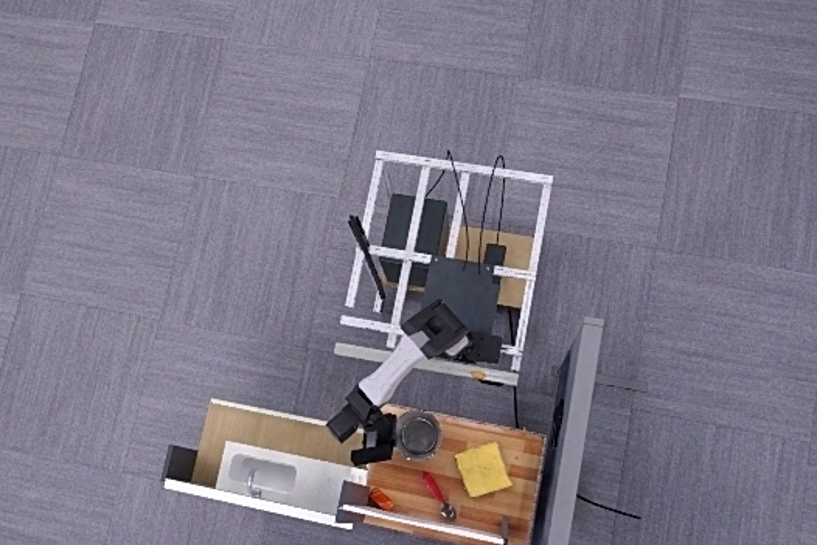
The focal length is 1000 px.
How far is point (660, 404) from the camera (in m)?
2.948
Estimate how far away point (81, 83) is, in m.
3.494
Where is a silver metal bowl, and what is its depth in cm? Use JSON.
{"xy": [415, 440], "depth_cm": 241.0}
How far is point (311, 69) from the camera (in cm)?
336.6
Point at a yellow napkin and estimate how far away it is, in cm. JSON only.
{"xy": [477, 469], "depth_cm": 239.9}
